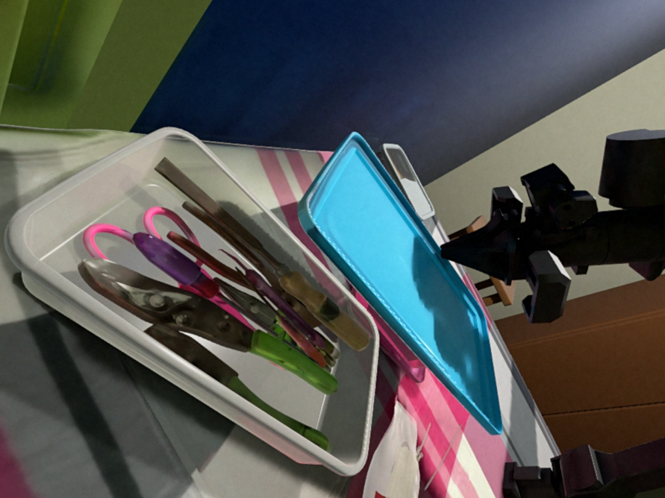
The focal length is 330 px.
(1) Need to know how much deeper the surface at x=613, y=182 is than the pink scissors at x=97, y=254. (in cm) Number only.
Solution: 8.5
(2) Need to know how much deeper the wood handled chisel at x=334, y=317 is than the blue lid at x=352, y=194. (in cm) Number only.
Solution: 4.6
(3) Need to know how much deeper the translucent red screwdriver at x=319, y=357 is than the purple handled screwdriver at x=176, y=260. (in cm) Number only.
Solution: 7.4
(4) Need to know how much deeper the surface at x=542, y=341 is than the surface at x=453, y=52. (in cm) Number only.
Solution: 122.8
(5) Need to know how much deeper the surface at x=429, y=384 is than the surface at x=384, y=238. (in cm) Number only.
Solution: 20.5
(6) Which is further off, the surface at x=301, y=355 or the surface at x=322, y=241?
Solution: surface at x=301, y=355
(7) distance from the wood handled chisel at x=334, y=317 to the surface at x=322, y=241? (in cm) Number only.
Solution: 14.5
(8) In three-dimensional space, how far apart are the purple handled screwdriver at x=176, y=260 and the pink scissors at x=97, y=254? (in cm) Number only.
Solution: 4.9
